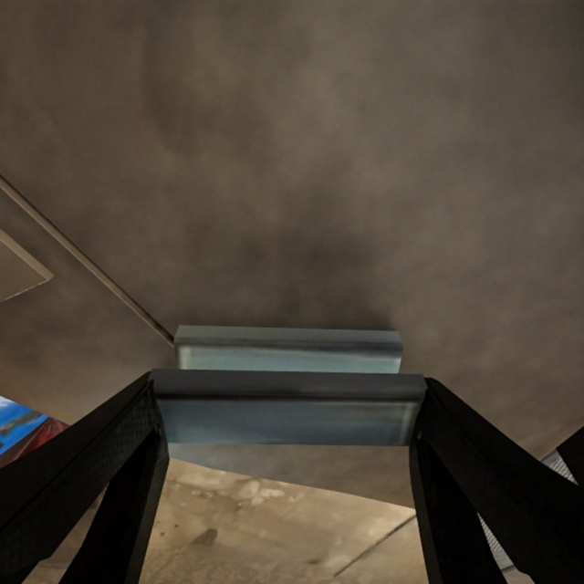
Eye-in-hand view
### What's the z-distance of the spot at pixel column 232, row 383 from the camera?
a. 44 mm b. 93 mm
b

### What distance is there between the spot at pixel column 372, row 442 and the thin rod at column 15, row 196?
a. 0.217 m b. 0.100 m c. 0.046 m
b

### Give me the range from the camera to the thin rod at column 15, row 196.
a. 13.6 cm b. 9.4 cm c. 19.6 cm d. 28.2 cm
b

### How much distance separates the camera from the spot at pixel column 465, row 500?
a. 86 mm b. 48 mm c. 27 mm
a

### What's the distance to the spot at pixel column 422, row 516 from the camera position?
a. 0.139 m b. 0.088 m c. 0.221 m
b

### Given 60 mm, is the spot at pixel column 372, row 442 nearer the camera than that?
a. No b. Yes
a

